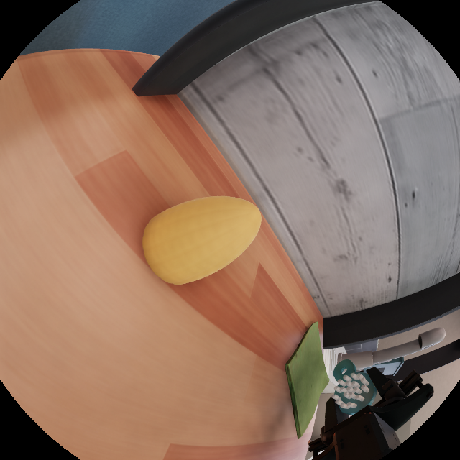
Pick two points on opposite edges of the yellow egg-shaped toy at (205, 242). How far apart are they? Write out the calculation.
True size ≈ 2.6 cm
Edges: (187, 201), (218, 270)
Apparent size = √((218 − 187)² + (270 − 201)²) = 76 px
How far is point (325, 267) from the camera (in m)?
0.188
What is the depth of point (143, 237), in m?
0.068
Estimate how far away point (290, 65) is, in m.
0.090
